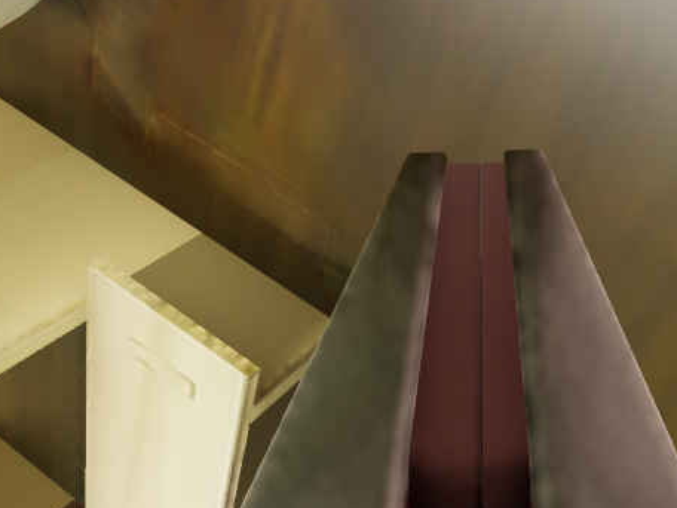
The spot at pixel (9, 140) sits 31 centimeters from the gripper's fingertips.
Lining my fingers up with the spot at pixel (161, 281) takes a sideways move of 11 centimeters left.
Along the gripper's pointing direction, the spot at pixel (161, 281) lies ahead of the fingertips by 19 centimeters.
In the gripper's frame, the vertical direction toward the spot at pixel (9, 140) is down.
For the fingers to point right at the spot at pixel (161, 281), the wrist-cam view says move down.
